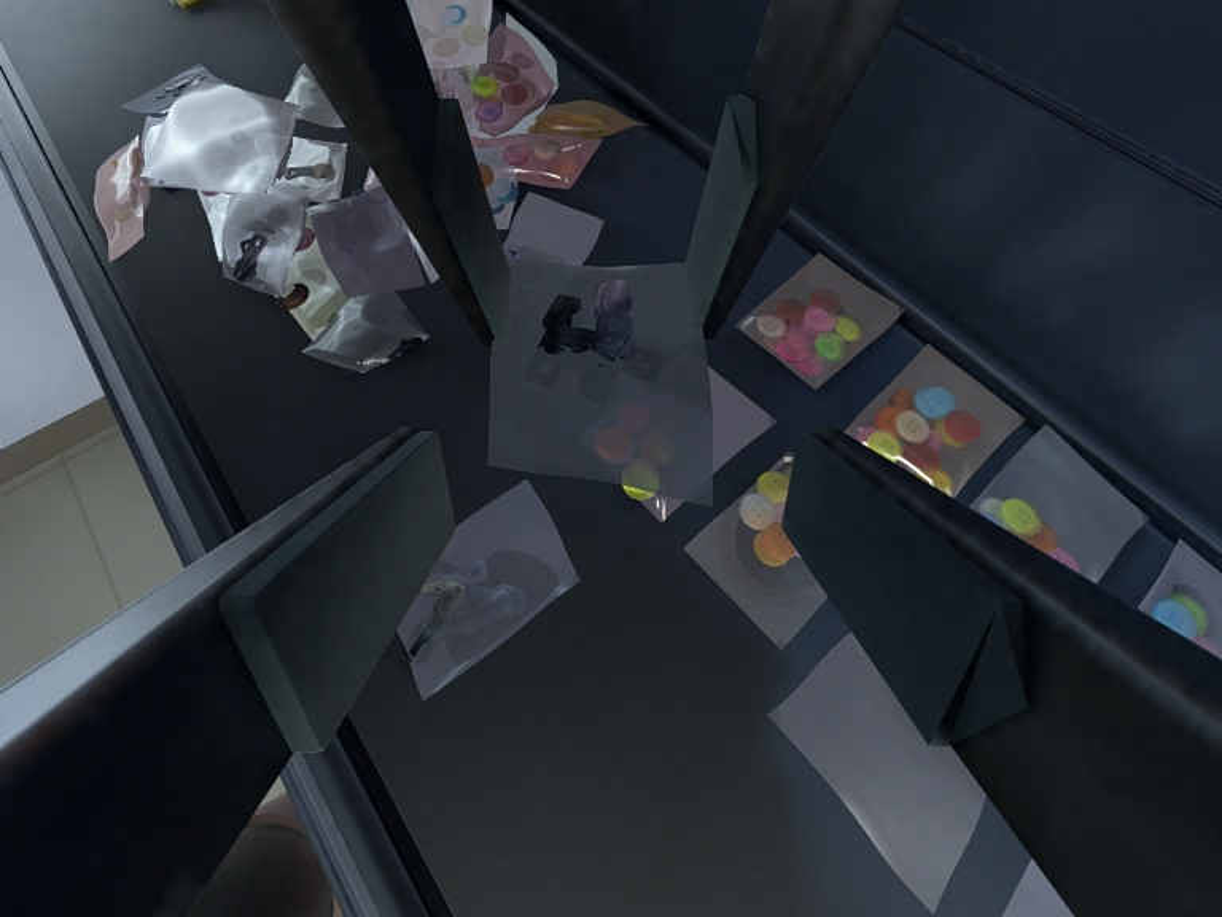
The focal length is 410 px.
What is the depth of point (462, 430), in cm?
18.1
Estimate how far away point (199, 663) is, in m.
0.034
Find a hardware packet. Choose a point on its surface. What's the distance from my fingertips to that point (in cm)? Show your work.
Where the fingertips would meet: at (617, 482), depth ≈ 7.9 cm
Hardware packet: at (559, 381), depth ≈ 9.6 cm
Ahead = object depth − fingertip depth = 9.6 − 7.9 = 1.7 cm
Right of the fingertips ≈ -1.3 cm
Down from the fingertips ≈ -2.2 cm
Total distance = √(ahead² + right² + down²) = √(1.7² + (-1.3)² + (-2.2)²) = 3.1 cm
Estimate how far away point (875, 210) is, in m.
0.198
